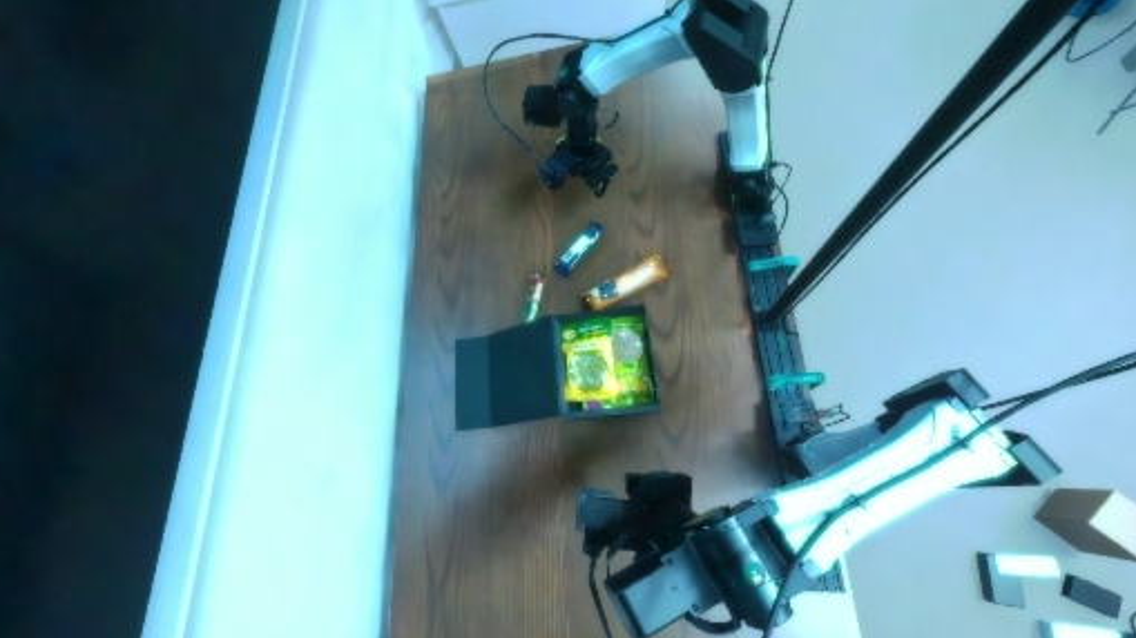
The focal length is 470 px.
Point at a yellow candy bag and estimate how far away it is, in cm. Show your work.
Position in the image: (585, 375)
Edges: (585, 321), (591, 398)
Size in the image = sqrt((591 - 585)**2 + (398 - 321)**2) = 77 px
True size ~ 15.6 cm
Distance from the camera = focal length * true size / size in the image = 470 * 15.6 / 77 = 95.2 cm
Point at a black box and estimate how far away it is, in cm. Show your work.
Position in the image: (527, 351)
Edges: (455, 376), (653, 358)
Size in the image = sqrt((653 - 455)**2 + (376 - 358)**2) = 199 px
True size ~ 42.3 cm
Distance from the camera = focal length * true size / size in the image = 470 * 42.3 / 199 = 99.9 cm
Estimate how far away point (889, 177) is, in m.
0.453
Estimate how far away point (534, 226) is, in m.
1.096
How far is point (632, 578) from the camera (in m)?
0.423
